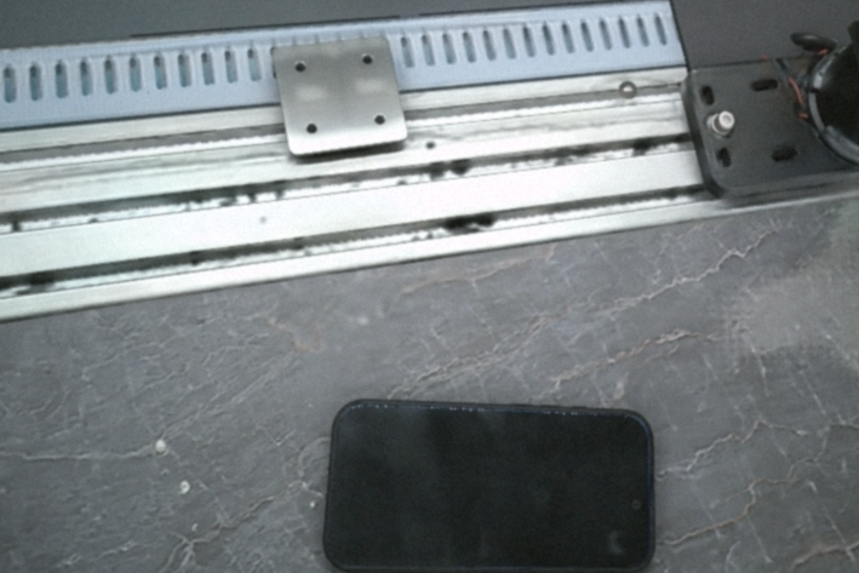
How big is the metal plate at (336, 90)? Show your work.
Real size ≈ 5.8 cm
Edge pixels: (280, 102), (398, 86)
Apparent size = √((398 - 280)² + (102 - 86)²) = 119 px
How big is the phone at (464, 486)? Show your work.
Real size ≈ 14.6 cm
Edge pixels: (333, 485), (650, 488)
Apparent size = √((650 - 333)² + (488 - 485)²) = 317 px
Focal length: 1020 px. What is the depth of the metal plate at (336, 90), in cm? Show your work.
Distance from the camera = focal length · real size / apparent size = 1020 · 5.8 / 119 = 49.7 cm
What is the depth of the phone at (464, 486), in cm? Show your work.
Distance from the camera = focal length · real size / apparent size = 1020 · 14.6 / 317 = 47.0 cm
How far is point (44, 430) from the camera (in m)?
0.438
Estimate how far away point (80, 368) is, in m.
0.449
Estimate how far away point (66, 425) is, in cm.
44.0
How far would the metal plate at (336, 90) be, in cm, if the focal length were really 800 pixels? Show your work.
Distance from the camera = focal length · real size / apparent size = 800 · 5.8 / 119 = 39.0 cm
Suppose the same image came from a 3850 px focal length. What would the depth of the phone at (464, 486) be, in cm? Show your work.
Distance from the camera = focal length · real size / apparent size = 3850 · 14.6 / 317 = 177.3 cm
